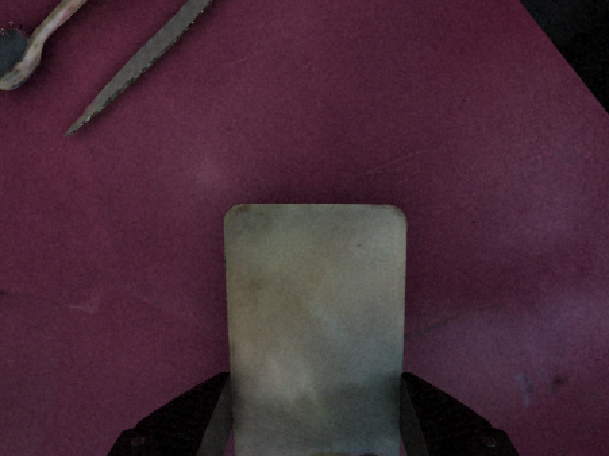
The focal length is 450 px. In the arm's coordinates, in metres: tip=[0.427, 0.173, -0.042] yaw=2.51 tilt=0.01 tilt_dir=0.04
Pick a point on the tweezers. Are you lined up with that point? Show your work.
Tweezers: at (116, 87)
Where the gripper would land: (316, 358)
Error right in the image ≈ -0.092 m
Error up in the image ≈ 0.140 m
Image right, in the arm's axes = (cos(yaw), sin(yaw)) = (cos(2.51), sin(2.51)) = (-0.807, 0.590)
Image up, in the arm's axes = (-sin(yaw), cos(yaw)) = (-0.590, -0.807)
Move = error right · image right + error up · image up = -0.092 · (-0.807, 0.590) + 0.140 · (-0.590, -0.807) = (-0.008, -0.167) m
Goal = tip + move = (0.427, 0.173) + (-0.008, -0.167) = (0.419, 0.006) m
Distance to move = √((-0.008)² + (-0.167)²) = 0.167 m
Lined up (within 0.02 m)? 0.167 ≥ 0.02, so no
